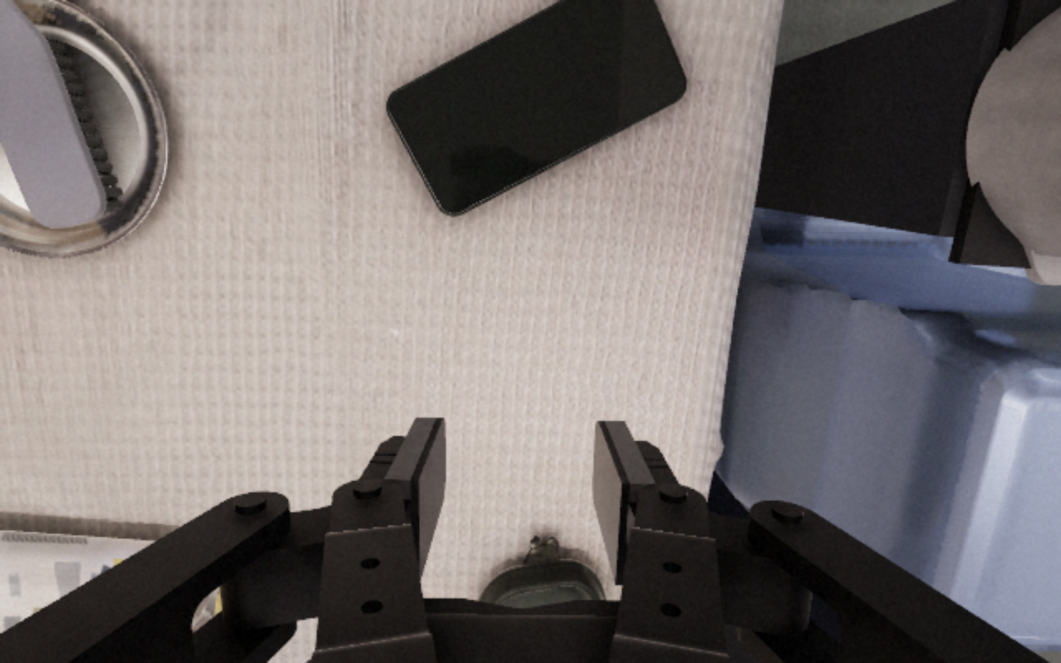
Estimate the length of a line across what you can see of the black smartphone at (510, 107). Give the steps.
Real size: about 15.7 cm
Edges: (411, 160), (665, 26)
Size in the image = sqrt((665 - 411)^2 + (160 - 26)^2) = 287 px
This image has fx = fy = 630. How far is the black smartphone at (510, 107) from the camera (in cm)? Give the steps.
Depth = focal length * real size / size in the image = 630 * 15.7 / 287 = 34.5 cm
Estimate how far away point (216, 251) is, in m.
0.37
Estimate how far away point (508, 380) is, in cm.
39.8
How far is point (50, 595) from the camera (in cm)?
37.1
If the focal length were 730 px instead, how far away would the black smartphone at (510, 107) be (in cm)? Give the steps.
Depth = focal length * real size / size in the image = 730 * 15.7 / 287 = 39.9 cm
